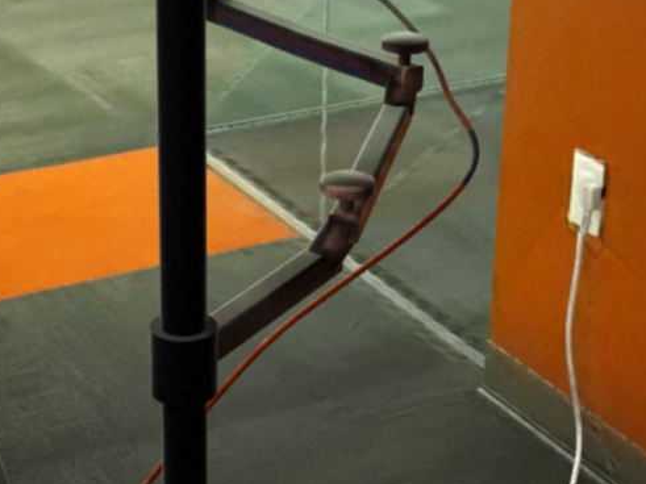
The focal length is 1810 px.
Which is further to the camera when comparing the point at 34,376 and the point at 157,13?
the point at 34,376

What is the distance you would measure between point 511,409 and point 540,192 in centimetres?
40.1

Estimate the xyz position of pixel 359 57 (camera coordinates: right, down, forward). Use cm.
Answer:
(2.9, -14.6, 142.7)

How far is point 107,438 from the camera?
291.5 centimetres

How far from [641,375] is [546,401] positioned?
0.259 metres

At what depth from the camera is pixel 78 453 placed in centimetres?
287.2

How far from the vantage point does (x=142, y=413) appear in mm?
2990

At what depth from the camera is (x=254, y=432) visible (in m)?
2.944

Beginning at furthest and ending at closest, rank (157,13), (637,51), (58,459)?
1. (58,459)
2. (637,51)
3. (157,13)

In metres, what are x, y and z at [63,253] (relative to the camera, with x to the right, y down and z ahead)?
(-0.509, 0.022, 3.556)

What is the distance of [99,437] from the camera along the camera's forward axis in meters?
2.918

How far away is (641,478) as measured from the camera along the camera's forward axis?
2754mm

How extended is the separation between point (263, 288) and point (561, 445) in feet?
6.018

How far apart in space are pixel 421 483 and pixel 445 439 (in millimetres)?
141

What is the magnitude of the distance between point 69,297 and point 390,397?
0.686 meters

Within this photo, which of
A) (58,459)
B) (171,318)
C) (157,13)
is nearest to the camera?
(157,13)

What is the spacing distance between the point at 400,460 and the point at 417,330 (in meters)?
0.456

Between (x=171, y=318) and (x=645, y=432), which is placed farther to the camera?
(x=645, y=432)

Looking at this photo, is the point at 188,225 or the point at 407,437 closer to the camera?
the point at 188,225

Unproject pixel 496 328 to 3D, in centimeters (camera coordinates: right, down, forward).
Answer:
(29.1, 14.4, 303.8)

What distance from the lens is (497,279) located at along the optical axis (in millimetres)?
3005

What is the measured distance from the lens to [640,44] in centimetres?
256.8

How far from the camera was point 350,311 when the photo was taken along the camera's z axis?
3.353 metres
